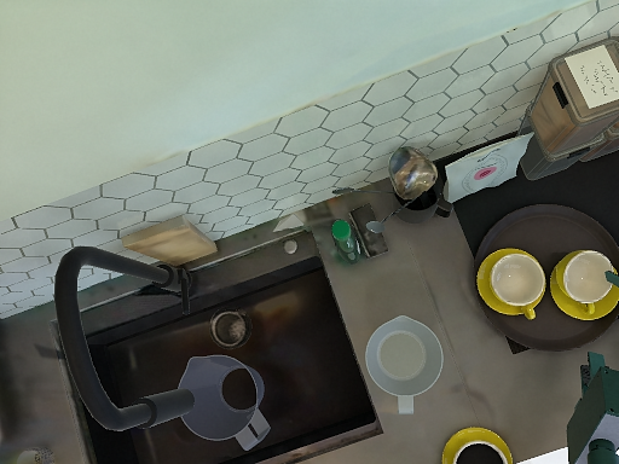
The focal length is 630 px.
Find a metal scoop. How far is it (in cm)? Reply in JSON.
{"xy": [404, 174], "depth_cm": 114.9}
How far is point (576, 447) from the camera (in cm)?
97.1
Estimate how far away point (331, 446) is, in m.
1.219
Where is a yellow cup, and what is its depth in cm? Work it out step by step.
Position in the image: (571, 273)
Opposite edges: (565, 255), (605, 295)
Apparent span = sqrt((605 - 565)**2 + (295 - 255)**2) = 57 px
Actual span ~ 9.9 cm
Distance from the camera = focal length * actual span / apparent span = 630 * 9.9 / 57 = 109.4 cm
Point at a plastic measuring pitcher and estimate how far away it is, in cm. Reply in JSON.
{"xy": [386, 363], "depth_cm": 121.3}
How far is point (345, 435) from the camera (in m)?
1.221
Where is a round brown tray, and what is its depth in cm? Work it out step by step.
Position in the image: (566, 235)
Opposite edges: (546, 204), (546, 351)
Apparent span = 351 - 204 = 147 px
Actual span ~ 27.8 cm
Distance from the camera = focal length * actual span / apparent span = 630 * 27.8 / 147 = 119.1 cm
